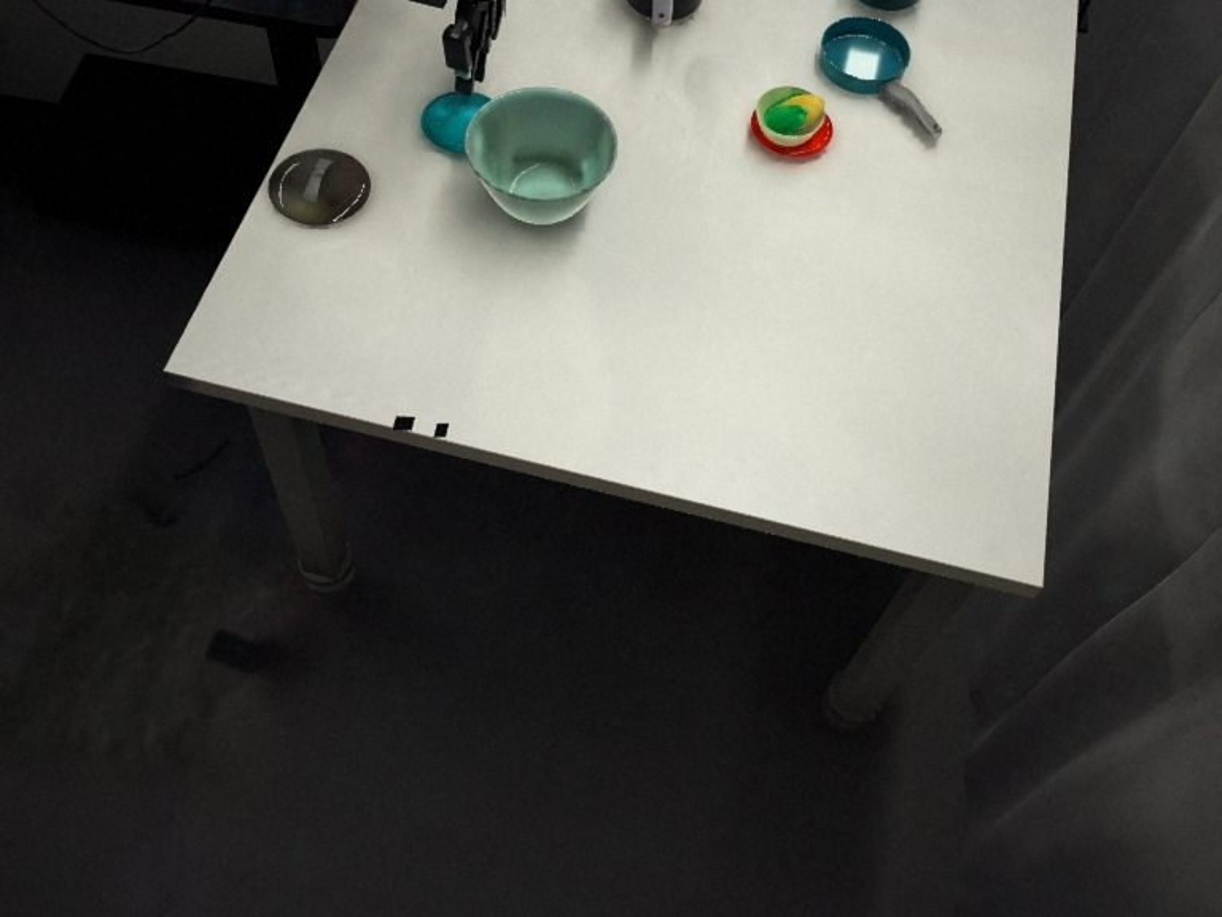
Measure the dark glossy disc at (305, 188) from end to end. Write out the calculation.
Real size ~ 11.3 cm
Edge pixels: (269, 192), (370, 181)
Size in pixels = sqrt((370 - 269)**2 + (192 - 181)**2) = 102 px
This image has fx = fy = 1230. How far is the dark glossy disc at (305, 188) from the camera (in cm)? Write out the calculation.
Distance = focal length * real size / size in pixels = 1230 * 11.3 / 102 = 136.3 cm
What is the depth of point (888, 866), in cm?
182.4
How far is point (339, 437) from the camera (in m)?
2.123
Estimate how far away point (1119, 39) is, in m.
2.201
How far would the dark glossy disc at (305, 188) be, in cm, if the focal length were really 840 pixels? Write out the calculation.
Distance = focal length * real size / size in pixels = 840 * 11.3 / 102 = 93.1 cm
